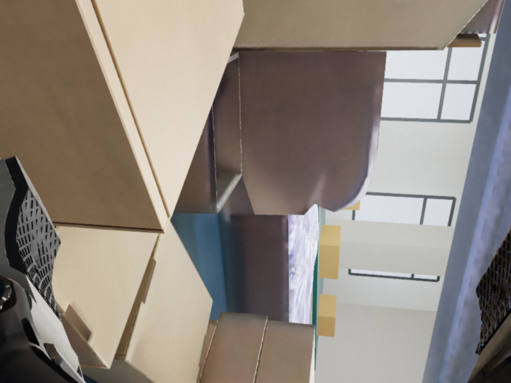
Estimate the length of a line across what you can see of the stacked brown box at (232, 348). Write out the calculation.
True span ~ 5.6 cm
Endpoints: (211, 344), (259, 354)
Span in pixels = sqrt((259 - 211)**2 + (354 - 344)**2) = 49 px
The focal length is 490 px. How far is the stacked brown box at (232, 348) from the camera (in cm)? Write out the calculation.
Depth = focal length * true span / span in pixels = 490 * 5.6 / 49 = 56.0 cm
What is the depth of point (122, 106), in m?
0.16
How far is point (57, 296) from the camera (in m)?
0.23
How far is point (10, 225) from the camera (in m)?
0.10
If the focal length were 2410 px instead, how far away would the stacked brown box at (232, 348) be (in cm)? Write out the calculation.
Depth = focal length * true span / span in pixels = 2410 * 5.6 / 49 = 275.4 cm
